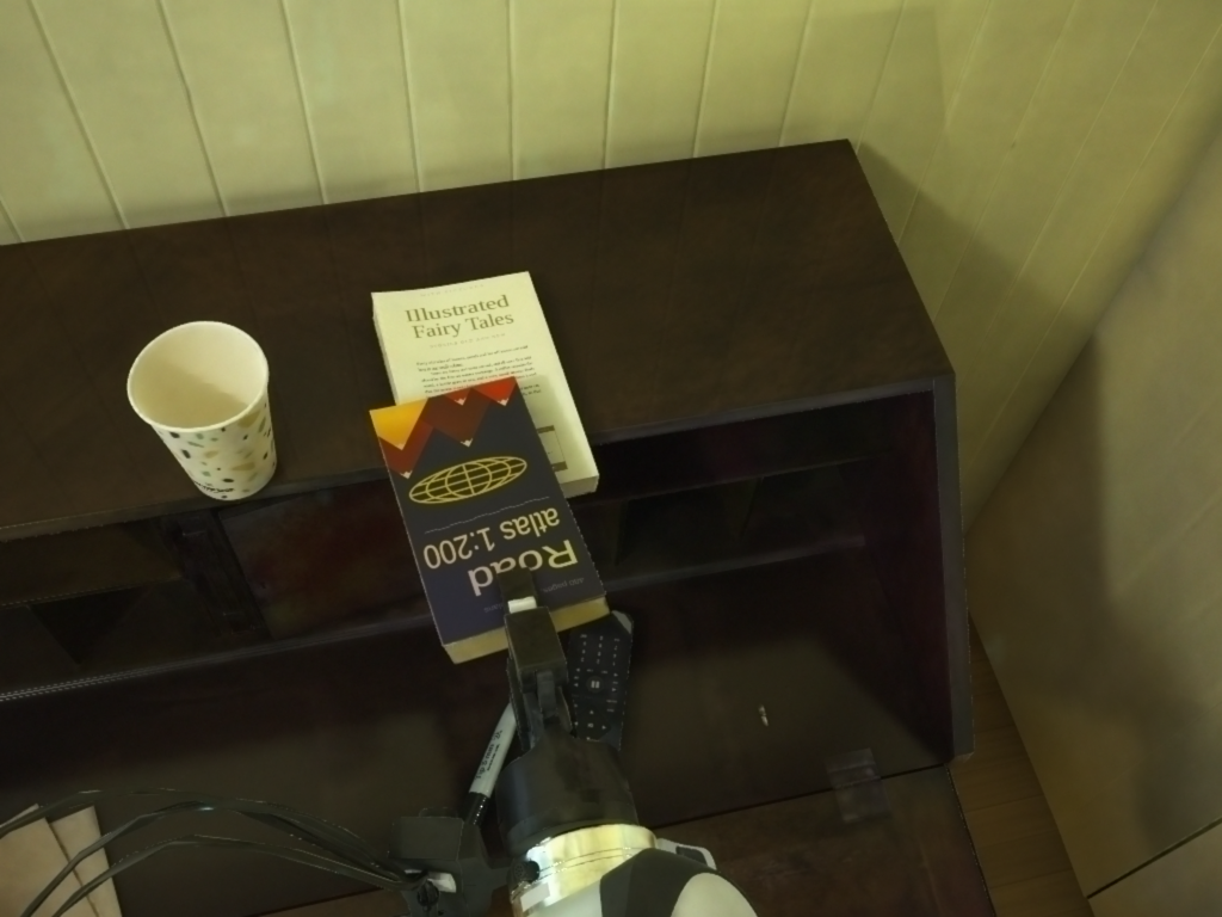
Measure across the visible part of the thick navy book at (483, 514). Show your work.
True size: about 10.6 cm
Opposite edges: (409, 539), (561, 490)
Size in pixels = sqrt((561 - 409)^2 + (539 - 490)^2) = 160 px
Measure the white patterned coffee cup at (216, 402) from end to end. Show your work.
True size: about 12.7 cm
Opposite edges: (161, 334), (274, 472)
Size in pixels = sqrt((274 - 161)^2 + (472 - 334)^2) = 178 px
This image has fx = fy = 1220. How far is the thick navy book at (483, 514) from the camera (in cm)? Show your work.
Distance = focal length * true size / size in pixels = 1220 * 10.6 / 160 = 80.8 cm
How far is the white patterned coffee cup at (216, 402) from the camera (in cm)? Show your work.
Distance = focal length * true size / size in pixels = 1220 * 12.7 / 178 = 87.0 cm
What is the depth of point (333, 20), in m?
0.903
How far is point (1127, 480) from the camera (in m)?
1.524
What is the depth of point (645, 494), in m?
1.032
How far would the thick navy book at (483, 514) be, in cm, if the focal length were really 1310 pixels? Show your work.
Distance = focal length * true size / size in pixels = 1310 * 10.6 / 160 = 86.8 cm
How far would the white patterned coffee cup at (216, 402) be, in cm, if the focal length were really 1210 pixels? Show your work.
Distance = focal length * true size / size in pixels = 1210 * 12.7 / 178 = 86.3 cm
